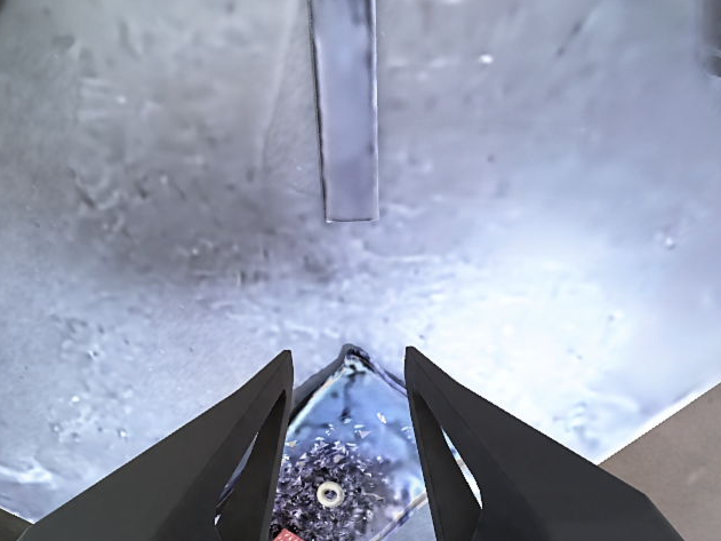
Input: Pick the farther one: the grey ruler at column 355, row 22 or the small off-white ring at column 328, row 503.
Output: small off-white ring
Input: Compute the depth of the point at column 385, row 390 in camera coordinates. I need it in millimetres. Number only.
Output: 164
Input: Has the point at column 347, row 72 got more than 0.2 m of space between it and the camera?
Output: no
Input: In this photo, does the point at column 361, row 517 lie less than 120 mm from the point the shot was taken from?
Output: no
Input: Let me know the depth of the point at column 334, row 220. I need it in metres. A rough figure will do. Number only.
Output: 0.14
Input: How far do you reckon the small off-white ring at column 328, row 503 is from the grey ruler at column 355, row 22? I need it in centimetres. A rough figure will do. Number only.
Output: 26
